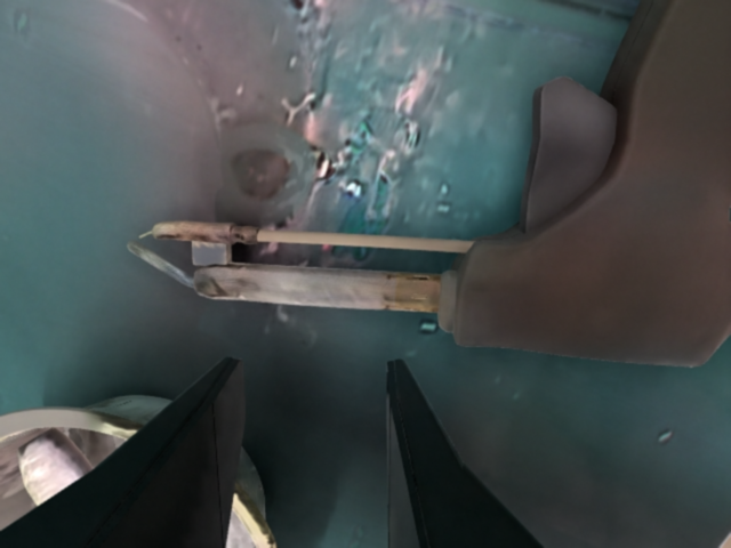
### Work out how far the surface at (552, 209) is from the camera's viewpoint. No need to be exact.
The camera is 13 cm from the surface at (552, 209).

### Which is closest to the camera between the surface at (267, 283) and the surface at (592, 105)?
the surface at (592, 105)

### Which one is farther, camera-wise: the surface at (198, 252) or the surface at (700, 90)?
The surface at (198, 252), by depth.

